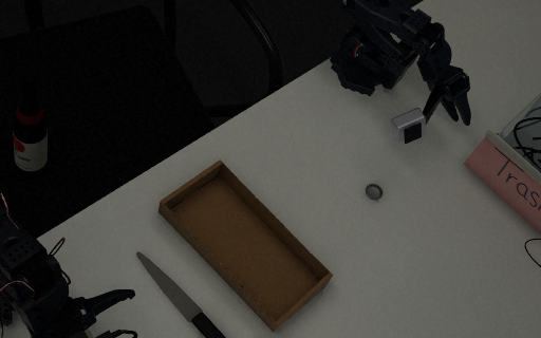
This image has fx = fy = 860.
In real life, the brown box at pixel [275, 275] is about 0.26 m long.
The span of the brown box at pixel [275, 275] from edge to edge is 0.13 m.
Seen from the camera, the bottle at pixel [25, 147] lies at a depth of 1.47 m.
